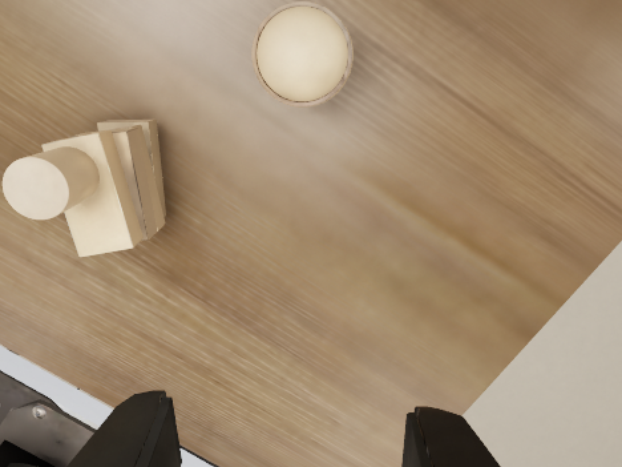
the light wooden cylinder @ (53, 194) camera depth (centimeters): 21
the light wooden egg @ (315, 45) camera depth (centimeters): 20
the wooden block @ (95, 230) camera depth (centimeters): 24
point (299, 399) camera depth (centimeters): 35
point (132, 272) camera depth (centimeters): 32
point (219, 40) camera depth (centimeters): 27
